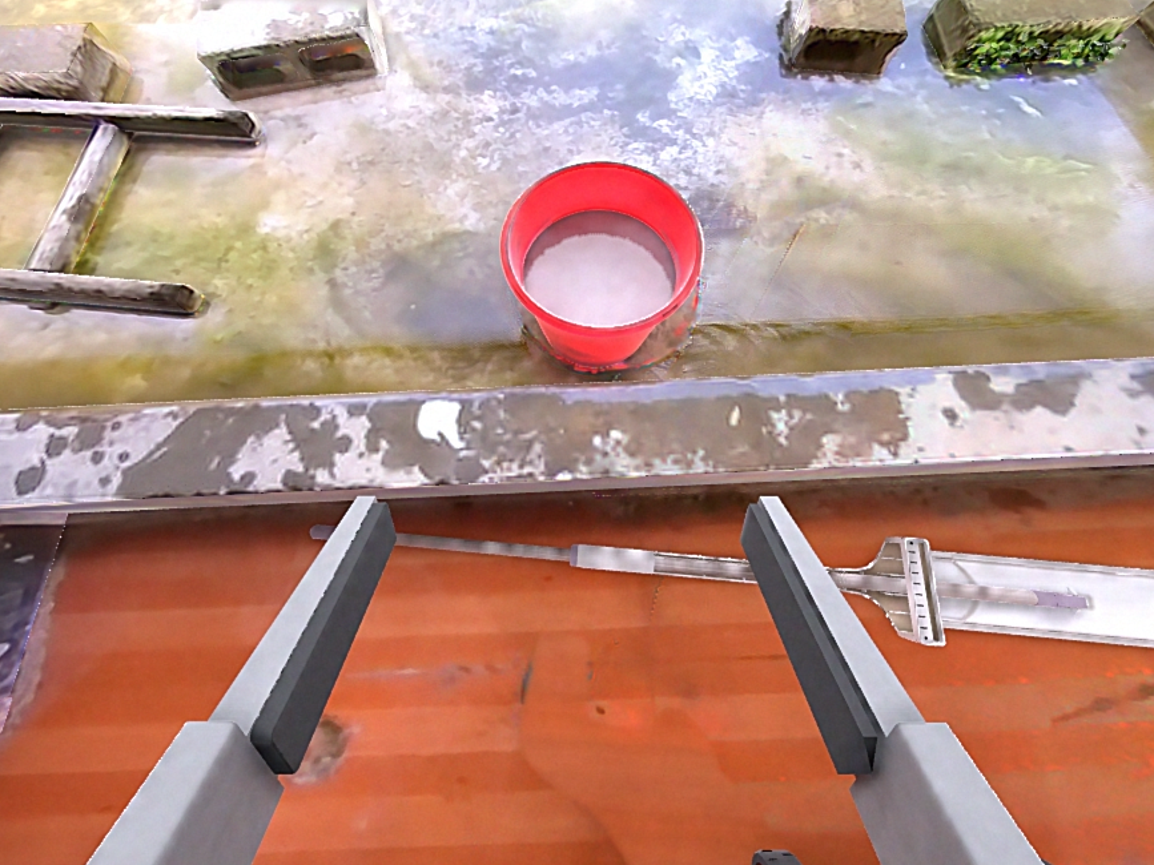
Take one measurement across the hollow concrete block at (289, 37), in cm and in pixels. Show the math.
Physical span ≈ 42.6 cm
Edge pixels: (197, 55), (380, 21)
Span in pixels = √((380 − 197)² + (55 − 21)²) = 186 px
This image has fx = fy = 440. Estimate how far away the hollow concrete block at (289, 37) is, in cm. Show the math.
Distance = focal length × physical span / span in pixels = 440 × 42.6 / 186 = 100.8 cm
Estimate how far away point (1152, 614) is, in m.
0.696
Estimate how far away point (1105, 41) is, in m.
1.082
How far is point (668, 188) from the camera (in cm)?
69.4
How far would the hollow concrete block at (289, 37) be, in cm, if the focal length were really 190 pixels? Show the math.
Distance = focal length × physical span / span in pixels = 190 × 42.6 / 186 = 43.5 cm
